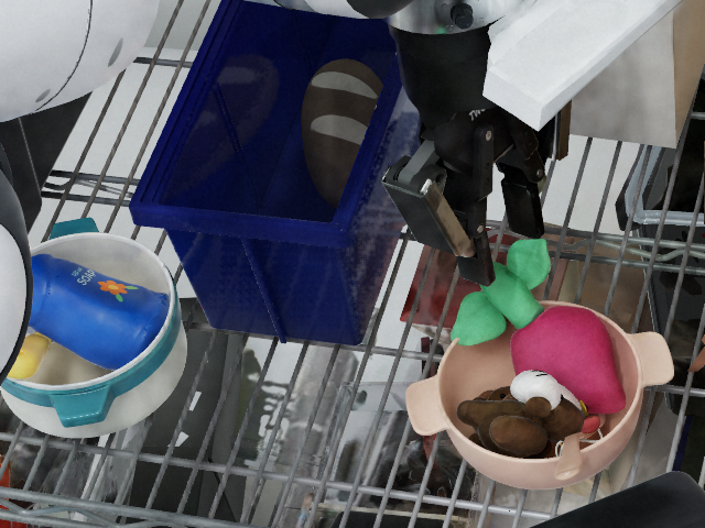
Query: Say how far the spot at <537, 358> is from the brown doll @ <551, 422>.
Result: about 0.05 m
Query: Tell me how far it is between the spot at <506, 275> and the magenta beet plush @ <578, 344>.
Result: about 0.06 m
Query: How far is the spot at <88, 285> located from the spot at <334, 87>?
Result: about 0.22 m
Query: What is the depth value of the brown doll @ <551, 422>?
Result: about 1.34 m
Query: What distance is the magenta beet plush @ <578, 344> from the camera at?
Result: about 1.37 m
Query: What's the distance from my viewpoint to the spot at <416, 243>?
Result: about 2.51 m
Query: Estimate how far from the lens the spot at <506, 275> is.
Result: about 1.39 m
